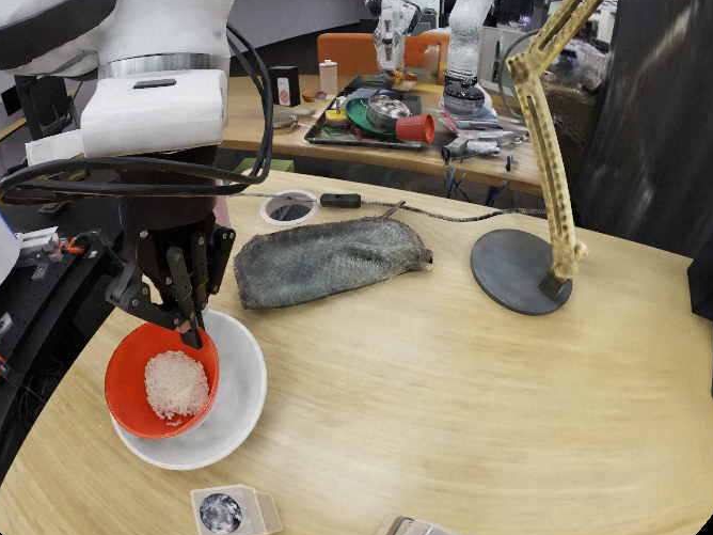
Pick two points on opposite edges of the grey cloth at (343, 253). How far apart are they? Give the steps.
Actual span ≈ 23.1 cm
Edges: (235, 279), (418, 236)
Span in the image = sqrt((418 - 235)^2 + (279 - 236)^2) = 188 px
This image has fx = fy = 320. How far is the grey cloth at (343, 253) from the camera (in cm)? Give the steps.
Depth = focal length * actual span / span in the image = 320 * 23.1 / 188 = 39.3 cm
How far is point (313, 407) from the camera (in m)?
0.257
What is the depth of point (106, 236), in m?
0.398
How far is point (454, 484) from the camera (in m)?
0.195
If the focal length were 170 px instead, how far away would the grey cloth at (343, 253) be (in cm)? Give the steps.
Depth = focal length * actual span / span in the image = 170 * 23.1 / 188 = 20.9 cm
